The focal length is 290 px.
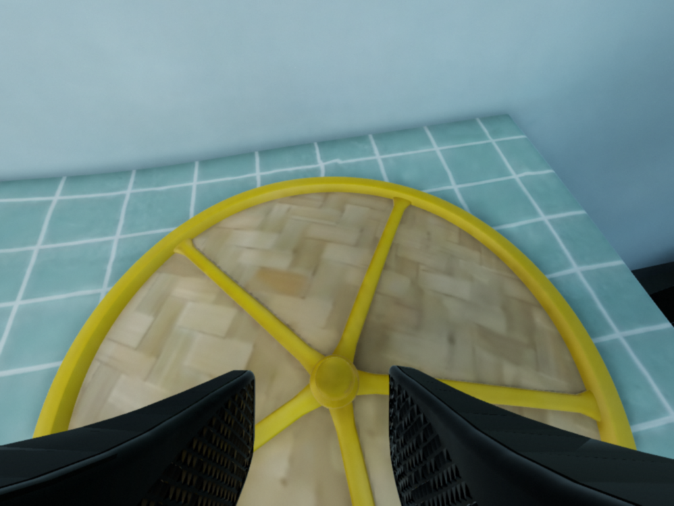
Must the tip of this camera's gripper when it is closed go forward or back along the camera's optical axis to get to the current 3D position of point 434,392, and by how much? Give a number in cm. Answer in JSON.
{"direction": "back", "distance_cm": 2.6}

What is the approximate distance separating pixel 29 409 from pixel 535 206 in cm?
31.1

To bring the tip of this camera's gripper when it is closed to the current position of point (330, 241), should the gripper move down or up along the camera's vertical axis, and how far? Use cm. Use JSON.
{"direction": "up", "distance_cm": 4.7}

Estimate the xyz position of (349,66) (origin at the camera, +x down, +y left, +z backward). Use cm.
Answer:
(-12.1, -0.8, -18.6)

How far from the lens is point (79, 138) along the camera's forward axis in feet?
0.621

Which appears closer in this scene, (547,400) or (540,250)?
(547,400)

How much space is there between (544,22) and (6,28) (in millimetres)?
301

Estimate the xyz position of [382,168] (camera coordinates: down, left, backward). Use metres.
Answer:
(-0.064, -0.035, -0.217)

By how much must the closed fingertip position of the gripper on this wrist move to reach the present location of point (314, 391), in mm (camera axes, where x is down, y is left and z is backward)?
(10, 4, -27)

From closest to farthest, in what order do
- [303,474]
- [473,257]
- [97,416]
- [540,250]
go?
[303,474] < [97,416] < [473,257] < [540,250]

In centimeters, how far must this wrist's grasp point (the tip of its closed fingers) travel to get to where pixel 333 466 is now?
4.0

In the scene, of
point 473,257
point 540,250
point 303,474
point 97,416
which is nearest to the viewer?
point 303,474

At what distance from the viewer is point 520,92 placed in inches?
9.12

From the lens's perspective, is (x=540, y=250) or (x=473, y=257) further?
(x=540, y=250)

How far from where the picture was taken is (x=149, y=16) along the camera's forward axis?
144 millimetres

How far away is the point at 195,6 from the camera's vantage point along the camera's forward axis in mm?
145

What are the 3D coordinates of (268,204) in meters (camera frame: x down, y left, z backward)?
(-0.030, 0.043, -0.179)

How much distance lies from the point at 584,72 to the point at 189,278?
1.065ft

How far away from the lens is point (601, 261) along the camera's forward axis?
178 mm

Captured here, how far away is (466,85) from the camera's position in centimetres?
21.6

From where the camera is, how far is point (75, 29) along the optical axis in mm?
143

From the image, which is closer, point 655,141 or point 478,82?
point 478,82

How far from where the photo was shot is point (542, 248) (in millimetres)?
183

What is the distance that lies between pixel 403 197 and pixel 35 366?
0.726ft

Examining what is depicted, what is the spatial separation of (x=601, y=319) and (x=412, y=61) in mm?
195

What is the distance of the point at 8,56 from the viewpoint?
0.146m

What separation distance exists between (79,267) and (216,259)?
3.78 inches
